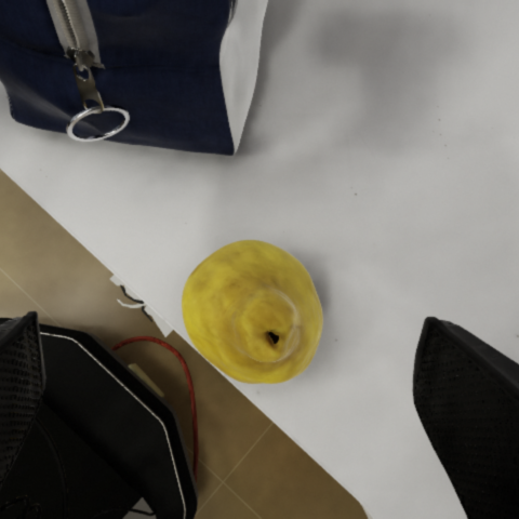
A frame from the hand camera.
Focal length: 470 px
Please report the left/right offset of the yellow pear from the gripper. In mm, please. 18 to the right
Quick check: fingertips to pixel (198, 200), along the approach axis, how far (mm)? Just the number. 168
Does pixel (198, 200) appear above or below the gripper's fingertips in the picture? above
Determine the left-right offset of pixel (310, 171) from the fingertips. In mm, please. 49 to the right
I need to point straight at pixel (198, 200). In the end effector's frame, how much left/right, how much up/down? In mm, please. 19 to the left, 12 down
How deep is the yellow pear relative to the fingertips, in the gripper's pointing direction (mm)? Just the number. 62
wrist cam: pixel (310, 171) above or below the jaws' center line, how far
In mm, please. 3 up
